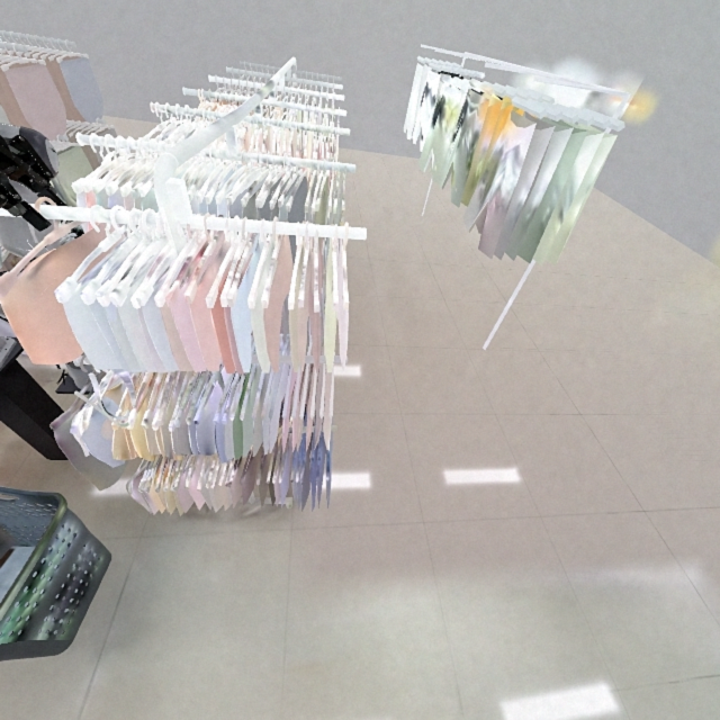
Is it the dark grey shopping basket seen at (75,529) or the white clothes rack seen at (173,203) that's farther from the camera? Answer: I'd go with the dark grey shopping basket.
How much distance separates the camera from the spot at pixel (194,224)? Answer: The camera is 52.2 cm from the spot at pixel (194,224).
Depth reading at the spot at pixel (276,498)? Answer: Close to 102.6 cm.
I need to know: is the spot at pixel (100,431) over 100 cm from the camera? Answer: no
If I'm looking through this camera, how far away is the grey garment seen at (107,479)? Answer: The grey garment seen at (107,479) sits about 79.8 cm away.
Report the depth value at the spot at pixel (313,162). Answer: The camera is 81.5 cm from the spot at pixel (313,162).
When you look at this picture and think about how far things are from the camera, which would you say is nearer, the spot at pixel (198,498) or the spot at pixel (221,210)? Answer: The closer one is the spot at pixel (221,210).
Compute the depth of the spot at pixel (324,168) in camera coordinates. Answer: Roughly 82.2 cm from the viewpoint.
